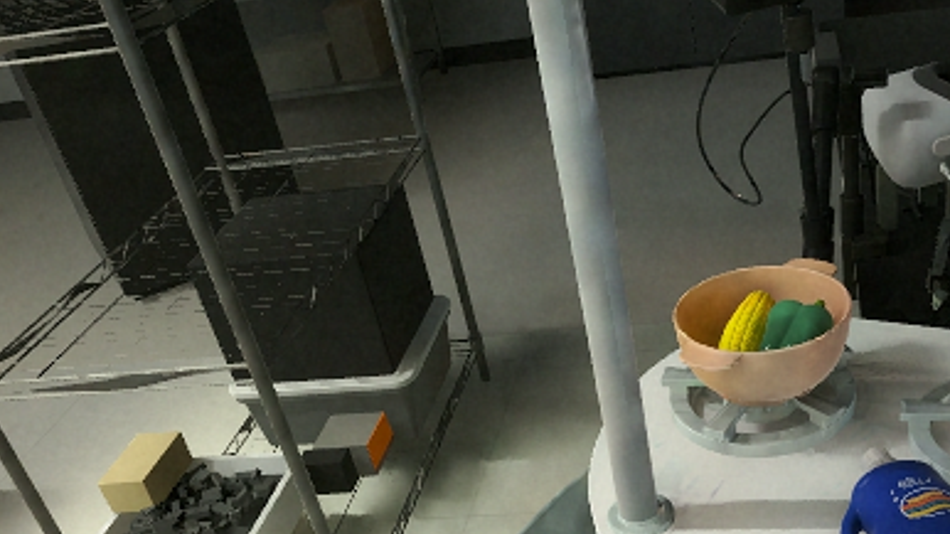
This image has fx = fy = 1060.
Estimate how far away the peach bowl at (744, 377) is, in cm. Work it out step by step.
Real span ≈ 11.1 cm
Opposite edges: (682, 350), (851, 321)
Apparent span = √((851 - 682)² + (350 - 321)²) = 171 px
Depth = focal length · real span / apparent span = 1060 · 11.1 / 171 = 68.8 cm
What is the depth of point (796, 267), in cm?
75.5
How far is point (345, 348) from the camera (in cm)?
207.6
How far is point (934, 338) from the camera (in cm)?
80.0
